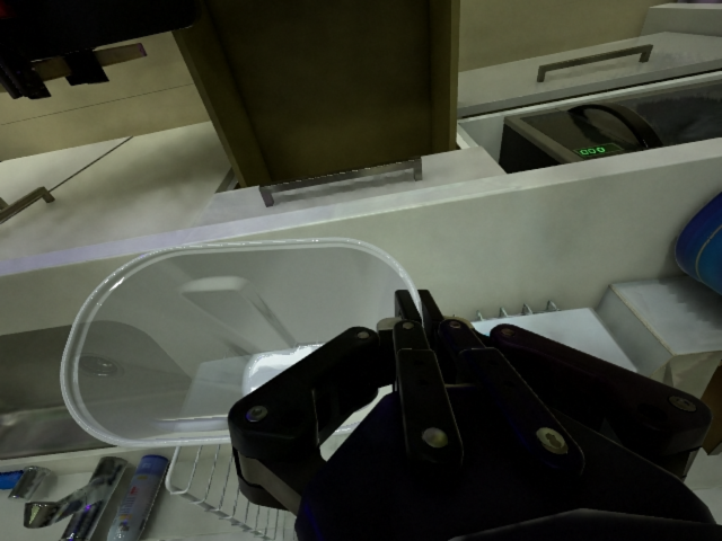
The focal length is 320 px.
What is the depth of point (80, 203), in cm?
63.0
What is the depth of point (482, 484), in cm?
6.6
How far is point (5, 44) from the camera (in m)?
0.314
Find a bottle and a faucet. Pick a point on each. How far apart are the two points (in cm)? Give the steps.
Bottle: pixel (128, 515), depth ≈ 67.5 cm
Faucet: pixel (105, 477), depth ≈ 73.5 cm
Gap in the image plane ≈ 10.5 cm
Depth gap = 73.5 - 67.5 = 6.0 cm
Distance = √(gap in the image plane² + depth gap²) = √(10.5² + 6.0²) = 12.1 cm
